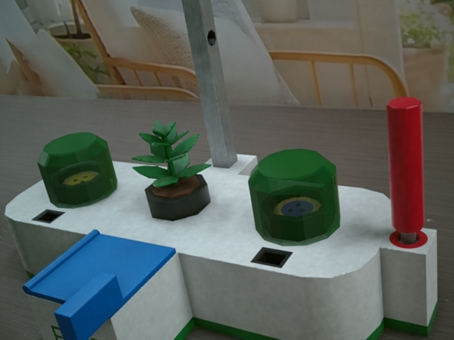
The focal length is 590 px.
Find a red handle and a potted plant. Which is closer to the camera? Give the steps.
Red handle: pixel (408, 149), depth: about 33.2 cm
Potted plant: pixel (177, 196), depth: about 43.2 cm
Compare the depths: 33.2 < 43.2
Closer: red handle
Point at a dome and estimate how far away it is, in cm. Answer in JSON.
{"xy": [311, 189], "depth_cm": 36.3}
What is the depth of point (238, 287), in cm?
38.1
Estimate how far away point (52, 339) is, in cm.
38.9
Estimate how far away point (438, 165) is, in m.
0.580
